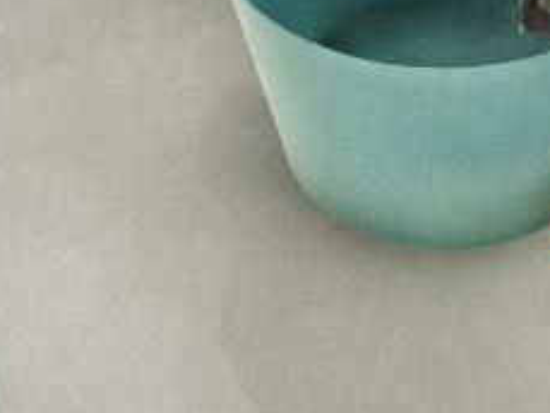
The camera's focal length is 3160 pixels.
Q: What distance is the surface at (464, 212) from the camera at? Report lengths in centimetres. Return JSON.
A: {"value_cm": 65.2}
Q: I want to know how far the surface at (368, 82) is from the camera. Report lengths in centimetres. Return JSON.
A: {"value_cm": 61.9}
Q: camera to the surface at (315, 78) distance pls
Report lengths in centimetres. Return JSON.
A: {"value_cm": 62.7}
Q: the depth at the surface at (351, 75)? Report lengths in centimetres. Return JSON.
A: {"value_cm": 61.9}
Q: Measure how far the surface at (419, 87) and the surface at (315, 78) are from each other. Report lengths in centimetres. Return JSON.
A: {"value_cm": 2.3}
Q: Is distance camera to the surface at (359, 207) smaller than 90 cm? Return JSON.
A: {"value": true}
